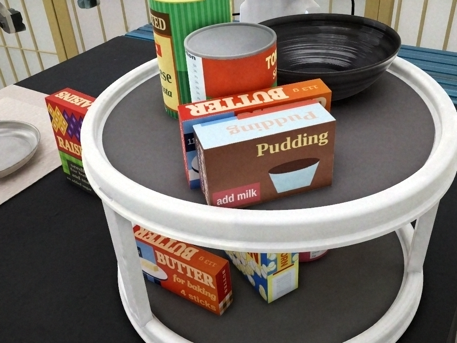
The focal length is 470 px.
Estimate the pudding box at 254,170's real width, not how big it looks in the image. Give it in centimeters. Round it. Reply in plain English. About 6 centimetres across.
how far between the pudding box at 254,170 and the butter box at 299,94
Give it in centimeters. Round it. Reply in plain English. That's roughly 6 centimetres.
The pudding box at 254,170 length? Give it in centimeters. Round it. Reply in plain English. I make the pudding box at 254,170 about 9 centimetres.
